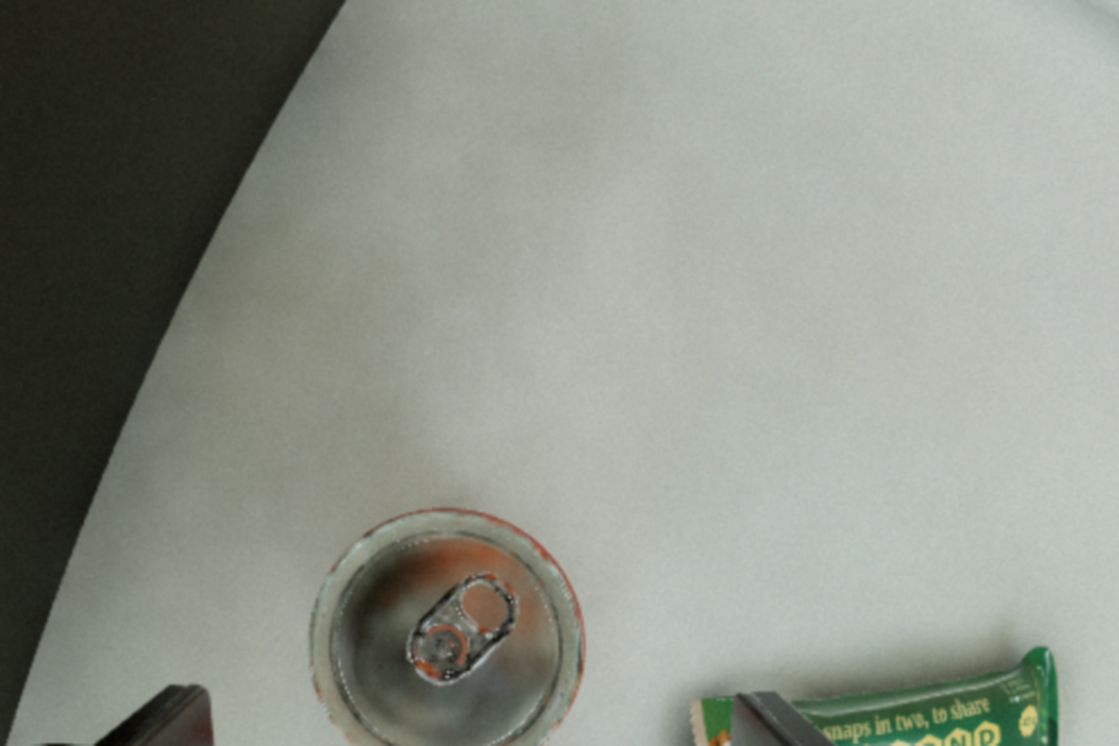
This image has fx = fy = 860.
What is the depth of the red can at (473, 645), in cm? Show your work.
Actual size: about 5.3 cm
Opposite edges: (309, 645), (585, 645)
Apparent size = 585 - 309 = 276 px
Depth = focal length * actual size / apparent size = 860 * 5.3 / 276 = 16.5 cm
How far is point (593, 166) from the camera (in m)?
0.29
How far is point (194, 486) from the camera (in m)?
0.27
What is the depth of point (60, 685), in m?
0.26
